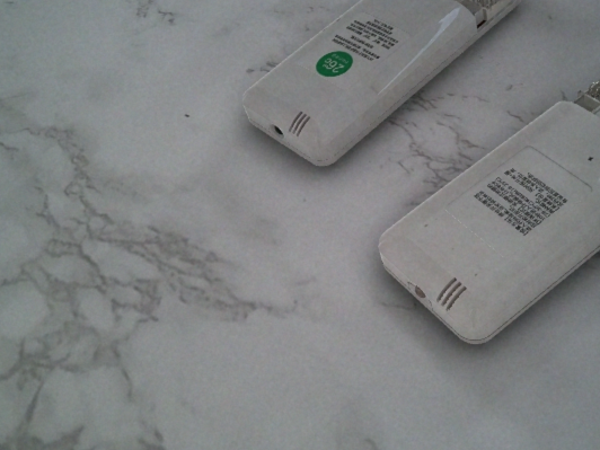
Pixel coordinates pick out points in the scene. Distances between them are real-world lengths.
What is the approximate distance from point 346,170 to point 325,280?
0.178 ft

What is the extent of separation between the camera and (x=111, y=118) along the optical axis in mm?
411

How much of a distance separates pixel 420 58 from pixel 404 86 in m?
0.01

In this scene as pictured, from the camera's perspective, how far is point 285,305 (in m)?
0.32

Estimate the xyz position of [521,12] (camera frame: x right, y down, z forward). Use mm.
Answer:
(100, -96, 387)

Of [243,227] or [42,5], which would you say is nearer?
[243,227]

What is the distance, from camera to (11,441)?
0.31 metres

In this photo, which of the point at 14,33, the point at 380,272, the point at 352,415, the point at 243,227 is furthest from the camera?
the point at 14,33

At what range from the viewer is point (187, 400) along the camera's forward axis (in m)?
0.30

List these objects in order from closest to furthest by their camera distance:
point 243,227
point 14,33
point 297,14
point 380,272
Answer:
point 380,272 → point 243,227 → point 297,14 → point 14,33

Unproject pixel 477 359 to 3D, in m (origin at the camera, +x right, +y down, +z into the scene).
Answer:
(0.059, 0.045, 0.285)

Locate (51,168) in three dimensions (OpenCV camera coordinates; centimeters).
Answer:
(-11.3, -2.6, 39.9)

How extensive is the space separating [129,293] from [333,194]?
8.9 centimetres

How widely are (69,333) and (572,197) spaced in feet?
0.64

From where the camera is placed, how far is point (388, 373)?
290mm

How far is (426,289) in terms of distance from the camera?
28.9 cm

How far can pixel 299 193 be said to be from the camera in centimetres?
35.2

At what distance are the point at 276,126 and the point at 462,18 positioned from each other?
93mm

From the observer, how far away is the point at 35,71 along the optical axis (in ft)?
1.48

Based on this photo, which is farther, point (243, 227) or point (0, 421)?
point (243, 227)

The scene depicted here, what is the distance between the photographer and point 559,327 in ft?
0.94

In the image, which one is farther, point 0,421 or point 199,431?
point 0,421

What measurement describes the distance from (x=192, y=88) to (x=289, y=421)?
0.603 feet
